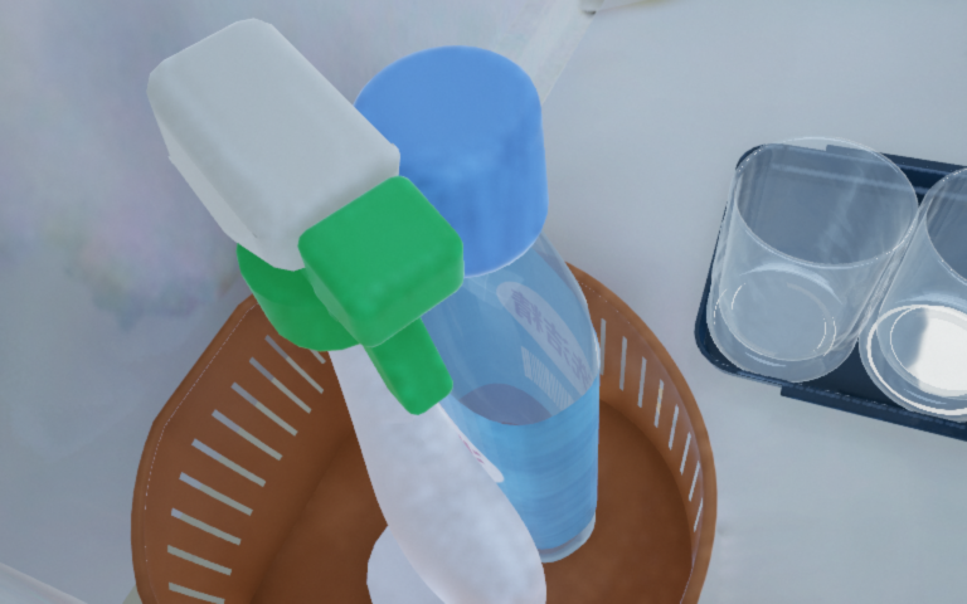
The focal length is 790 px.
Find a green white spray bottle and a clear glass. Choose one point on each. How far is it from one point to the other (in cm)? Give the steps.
Green white spray bottle: pixel (364, 295), depth: about 10.2 cm
Clear glass: pixel (768, 283), depth: about 30.2 cm
Gap in the image plane: about 12.4 cm
Depth gap = 30.2 - 10.2 = 20.0 cm
Total distance = sqrt(gap in the image plane^2 + depth gap^2) = sqrt(12.4^2 + 20.0^2) = 23.5 cm
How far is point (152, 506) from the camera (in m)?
0.269
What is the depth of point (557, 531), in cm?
28.8
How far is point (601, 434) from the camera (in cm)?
35.4
